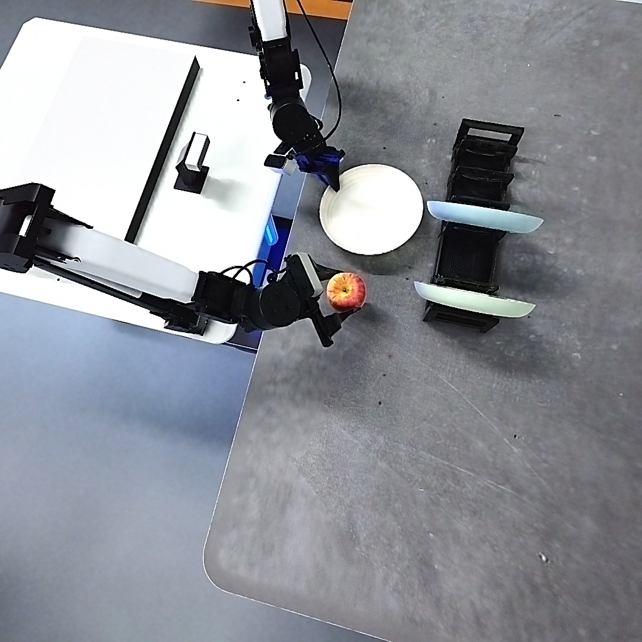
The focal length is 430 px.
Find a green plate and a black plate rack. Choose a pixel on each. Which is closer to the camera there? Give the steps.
Green plate: pixel (429, 293), depth ≈ 68.5 cm
Black plate rack: pixel (491, 162), depth ≈ 89.0 cm
Depths: 68.5 < 89.0
Closer to the camera: green plate
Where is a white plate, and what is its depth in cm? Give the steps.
Position in the image: (367, 194)
Edge pixels: (319, 209), (423, 209)
Size in the image = 423 - 319 = 104 px
Physical size ≈ 19.9 cm
Distance = focal length * physical size / size in the image = 430 * 19.9 / 104 = 82.3 cm
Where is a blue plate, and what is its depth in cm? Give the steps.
Position in the image: (484, 221)
Edge pixels: (428, 208), (538, 226)
Size in the image = sqrt((538 - 428)^2 + (226 - 208)^2) = 111 px
Physical size ≈ 18.0 cm
Distance = focal length * physical size / size in the image = 430 * 18.0 / 111 = 69.7 cm
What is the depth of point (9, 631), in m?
1.410
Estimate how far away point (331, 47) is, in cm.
193.1
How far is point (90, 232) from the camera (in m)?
0.513
